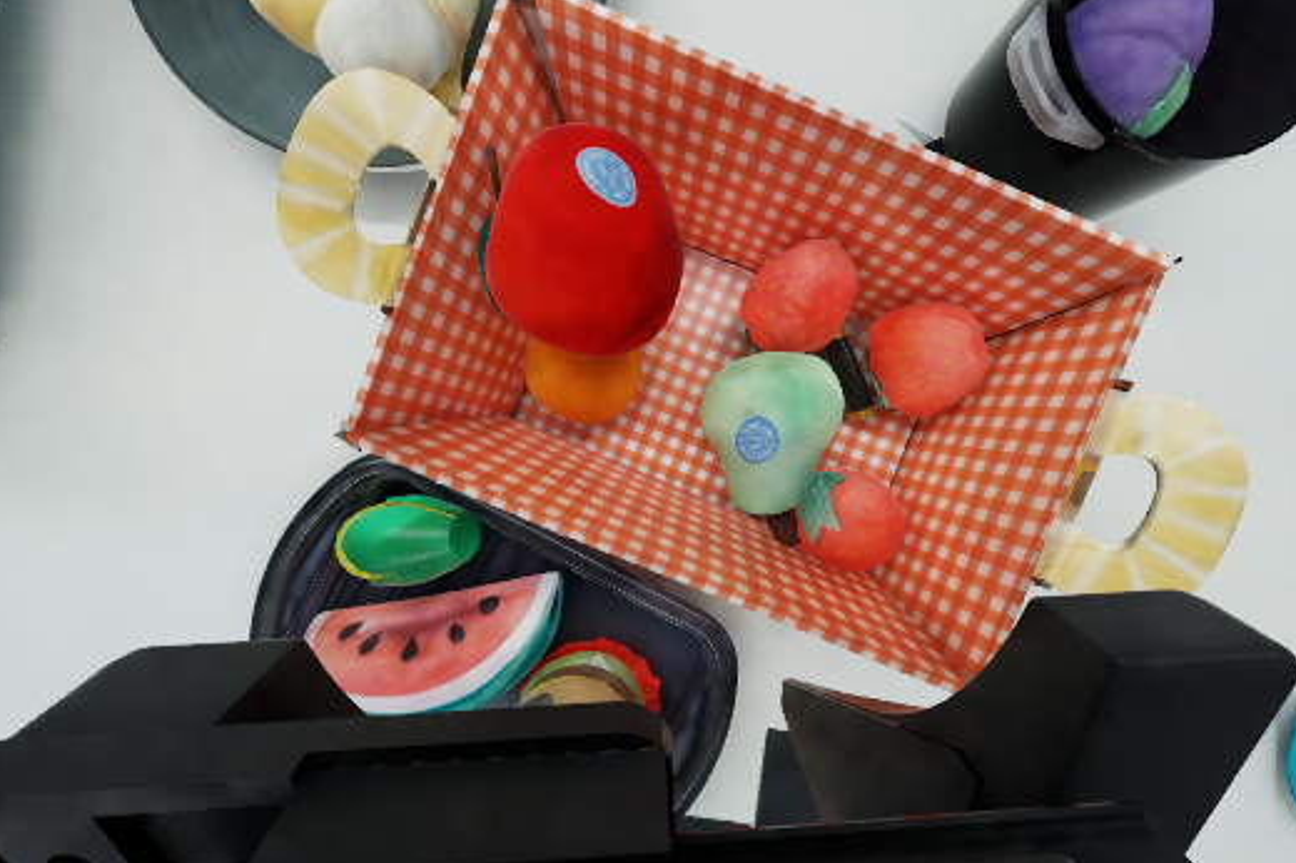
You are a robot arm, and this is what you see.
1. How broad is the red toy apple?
approx. 2.9 in
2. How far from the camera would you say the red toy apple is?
approx. 5.9 in
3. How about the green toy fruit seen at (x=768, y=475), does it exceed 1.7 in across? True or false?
true
